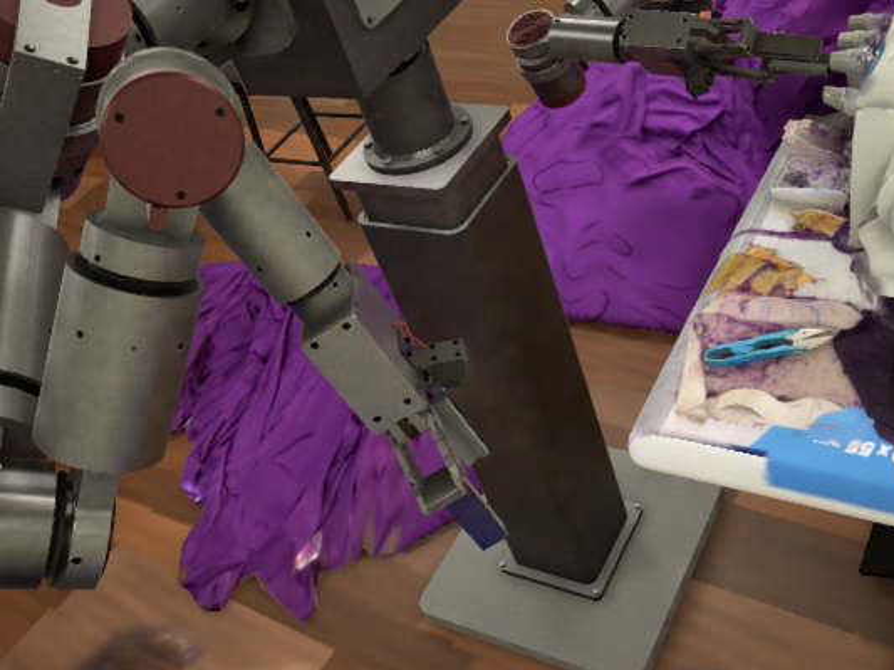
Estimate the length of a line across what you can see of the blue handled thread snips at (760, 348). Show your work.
Real size ~ 10.5 cm
Edge pixels: (704, 361), (810, 337)
Apparent size = sqrt((810 - 704)**2 + (361 - 337)**2) = 109 px
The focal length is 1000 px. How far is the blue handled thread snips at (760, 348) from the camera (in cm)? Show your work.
Distance = focal length * real size / apparent size = 1000 * 10.5 / 109 = 96.3 cm
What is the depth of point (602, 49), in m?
1.112
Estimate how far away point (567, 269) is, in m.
2.190
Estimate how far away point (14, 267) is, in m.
0.624
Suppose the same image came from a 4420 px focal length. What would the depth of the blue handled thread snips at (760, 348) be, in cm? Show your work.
Distance = focal length * real size / apparent size = 4420 * 10.5 / 109 = 425.8 cm
